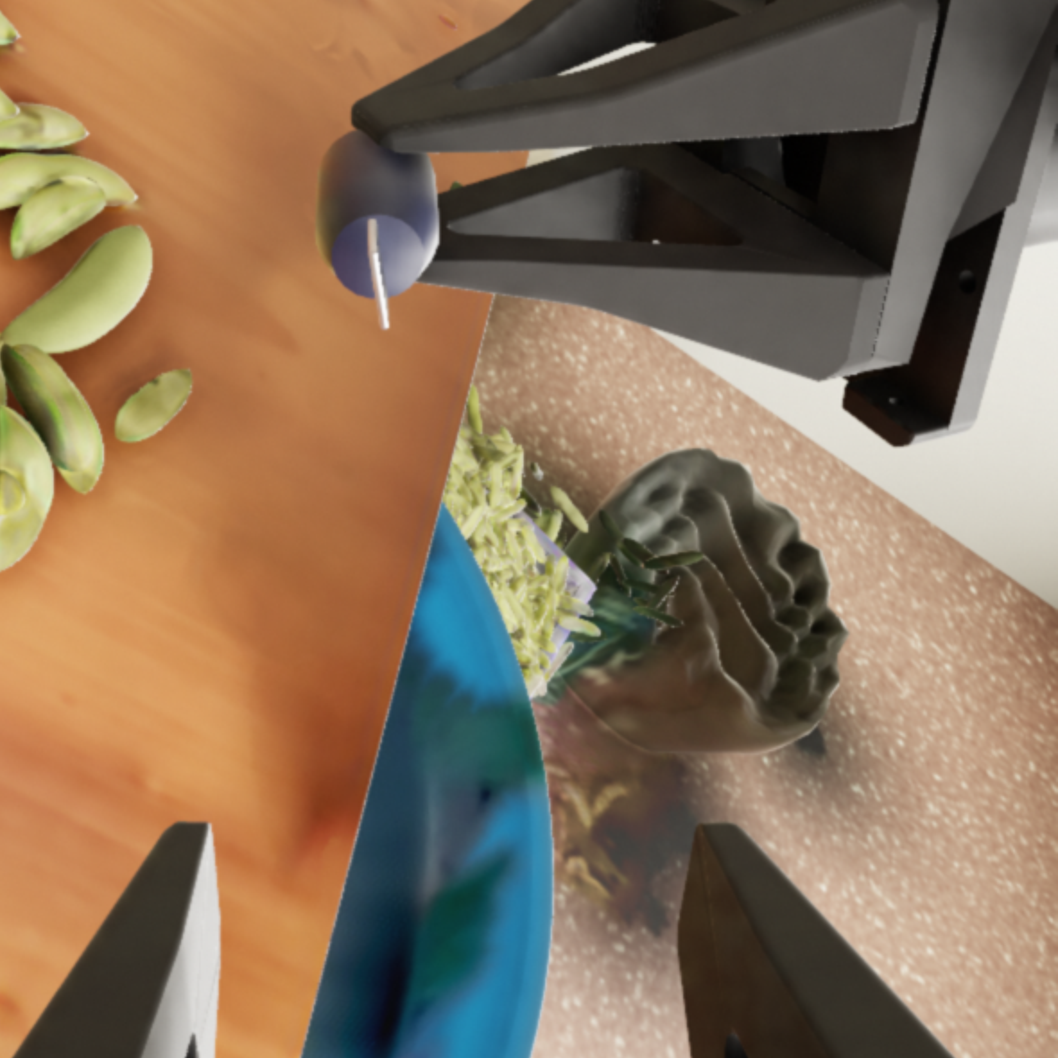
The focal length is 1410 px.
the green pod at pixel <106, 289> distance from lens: 12 inches.
